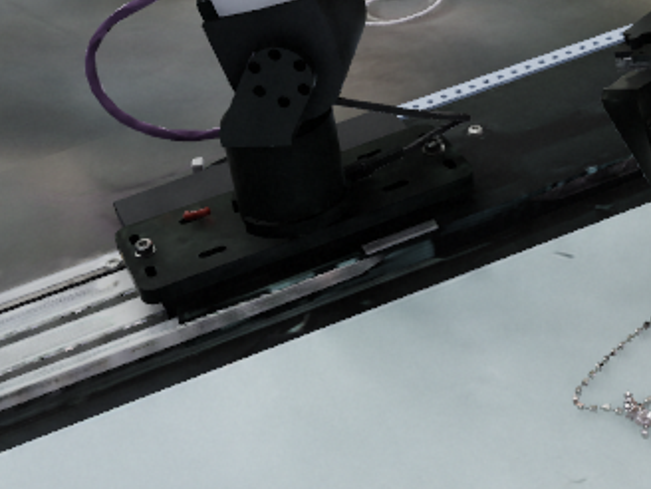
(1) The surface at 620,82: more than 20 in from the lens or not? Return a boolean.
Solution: true
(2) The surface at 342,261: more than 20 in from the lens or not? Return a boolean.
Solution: true
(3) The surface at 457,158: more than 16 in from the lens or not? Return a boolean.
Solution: true
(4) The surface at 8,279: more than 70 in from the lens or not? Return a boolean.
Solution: false
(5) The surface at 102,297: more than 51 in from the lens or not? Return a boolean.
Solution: false
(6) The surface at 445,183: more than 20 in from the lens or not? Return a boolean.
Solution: true
